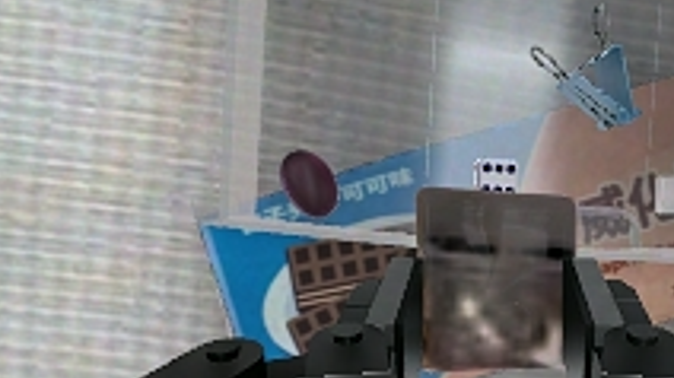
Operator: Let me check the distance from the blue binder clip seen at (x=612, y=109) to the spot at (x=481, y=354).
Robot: 10.7 cm
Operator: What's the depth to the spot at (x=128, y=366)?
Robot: 33.5 cm
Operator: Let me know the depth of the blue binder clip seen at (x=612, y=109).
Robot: 21.9 cm
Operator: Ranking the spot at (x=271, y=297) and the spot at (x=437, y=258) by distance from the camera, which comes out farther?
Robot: the spot at (x=271, y=297)
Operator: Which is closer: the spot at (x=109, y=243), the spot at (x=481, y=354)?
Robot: the spot at (x=481, y=354)
